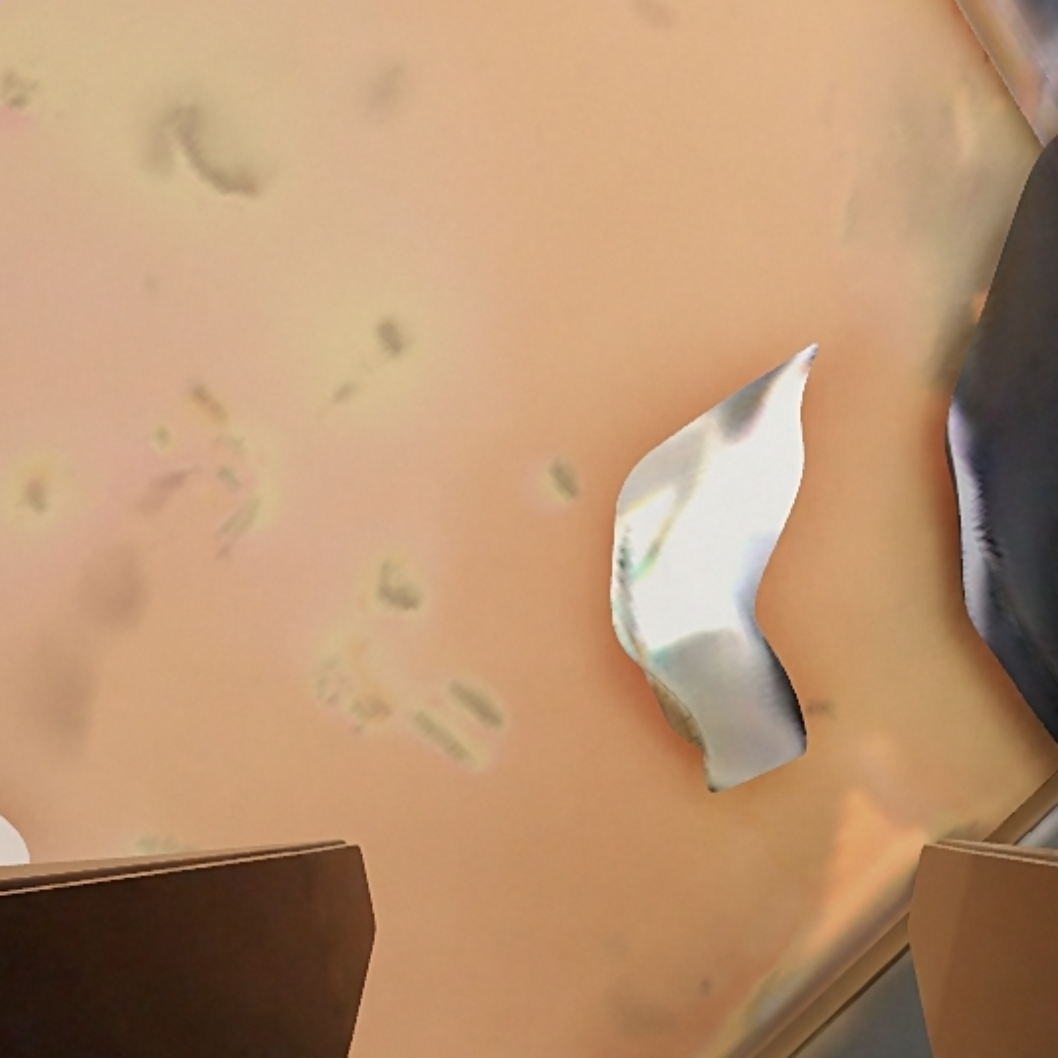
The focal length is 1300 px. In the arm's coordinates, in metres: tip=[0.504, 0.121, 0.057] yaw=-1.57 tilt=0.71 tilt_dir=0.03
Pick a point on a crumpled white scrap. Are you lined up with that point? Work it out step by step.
Crumpled white scrap: at (716, 537)
Spot straight below the gripper: (662, 830)
Offset right in the image ≈ 0.008 m
Offset up in the image ≈ 0.045 m
Image right, in the arm's axes = (cos(yaw), sin(yaw)) = (cos(-1.57), sin(-1.57)) = (0.001, -1.000)
Image up, in the arm's axes = (-sin(yaw), cos(yaw)) = (1.000, 0.001)
Move = offset right * image right + offset up * image up = 0.008 * (0.001, -1.000) + 0.045 * (1.000, 0.001) = (0.045, -0.008) m
Target = tip + move = (0.504, 0.121) + (0.045, -0.008) = (0.549, 0.113) m
Distance to move = sqrt(0.045^2 + (-0.008)^2) = 0.046 m
Lined up (within 0.02 m)? 0.046 >= 0.02, so no
